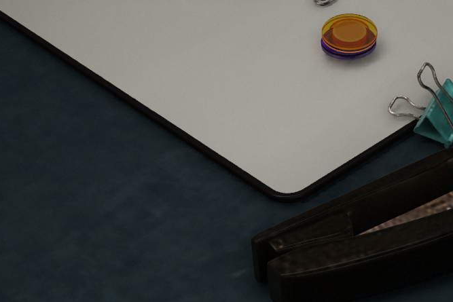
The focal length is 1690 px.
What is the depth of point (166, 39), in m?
0.93
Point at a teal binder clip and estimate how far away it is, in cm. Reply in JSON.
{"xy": [442, 103], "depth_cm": 86.0}
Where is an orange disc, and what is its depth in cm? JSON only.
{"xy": [337, 35], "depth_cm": 90.6}
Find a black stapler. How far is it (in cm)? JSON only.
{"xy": [369, 224], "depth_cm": 80.1}
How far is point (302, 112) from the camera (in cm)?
87.9
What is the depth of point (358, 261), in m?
0.76
